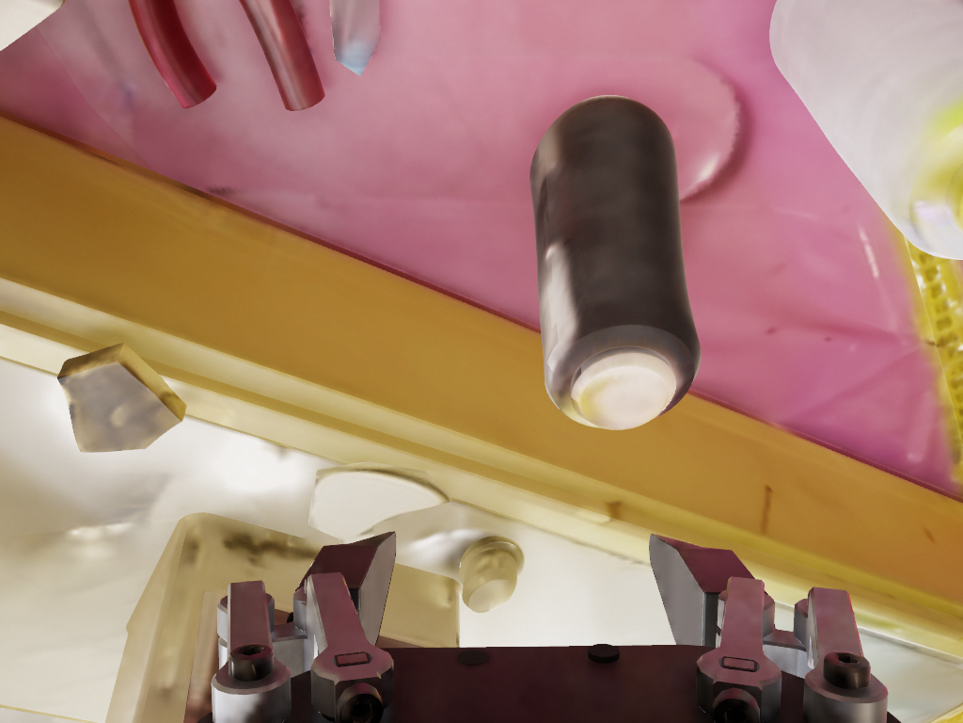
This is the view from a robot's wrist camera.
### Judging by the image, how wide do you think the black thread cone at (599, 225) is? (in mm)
around 44 mm

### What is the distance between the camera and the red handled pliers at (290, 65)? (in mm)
around 275 mm

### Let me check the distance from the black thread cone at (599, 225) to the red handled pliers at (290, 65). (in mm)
around 107 mm

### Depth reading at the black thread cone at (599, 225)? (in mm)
around 258 mm

